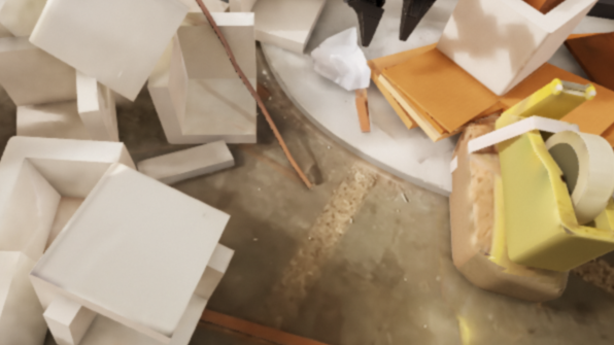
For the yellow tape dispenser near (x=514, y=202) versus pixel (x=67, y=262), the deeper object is the yellow tape dispenser near (x=514, y=202).
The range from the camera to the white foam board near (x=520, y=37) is 70.7 centimetres.
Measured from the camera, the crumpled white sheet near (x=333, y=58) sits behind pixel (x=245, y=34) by 12.0 centimetres.
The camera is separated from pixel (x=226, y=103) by 77.8 centimetres.
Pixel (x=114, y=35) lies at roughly 57.8 centimetres from the camera.
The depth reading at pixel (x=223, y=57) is 75.4 centimetres.
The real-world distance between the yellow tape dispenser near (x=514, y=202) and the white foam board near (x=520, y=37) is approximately 27.3 centimetres.
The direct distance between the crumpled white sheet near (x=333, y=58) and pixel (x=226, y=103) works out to 22.2 centimetres.
